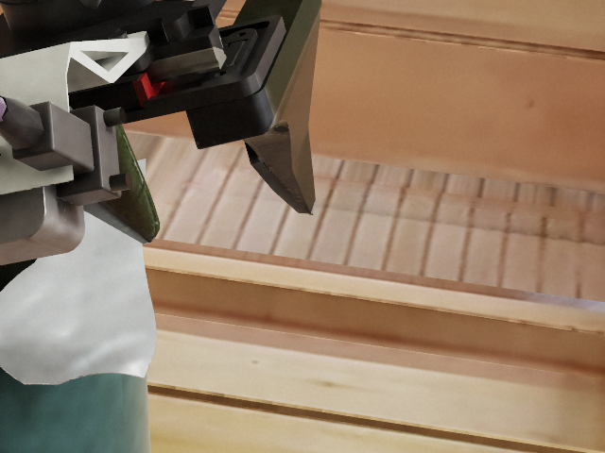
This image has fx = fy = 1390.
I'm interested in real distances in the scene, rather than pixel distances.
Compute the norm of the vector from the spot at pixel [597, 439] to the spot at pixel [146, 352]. The distance of the spot at pixel [597, 439] from the spot at pixel [146, 352] is about 0.351m.
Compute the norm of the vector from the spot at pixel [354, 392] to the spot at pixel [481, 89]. The distance of the spot at pixel [354, 392] from the spot at pixel [481, 89] is about 0.460m.
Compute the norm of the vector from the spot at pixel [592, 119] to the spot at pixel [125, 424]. The distance of the spot at pixel [592, 119] from the spot at pixel [125, 424] is about 0.683m.
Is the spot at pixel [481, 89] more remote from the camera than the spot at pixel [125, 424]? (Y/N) Y
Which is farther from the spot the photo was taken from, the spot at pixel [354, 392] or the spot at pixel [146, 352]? Between the spot at pixel [146, 352] and the spot at pixel [354, 392], the one that lies farther from the camera is the spot at pixel [354, 392].
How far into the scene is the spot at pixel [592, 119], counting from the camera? The spot at pixel [592, 119] lies at roughly 1.197m from the camera.
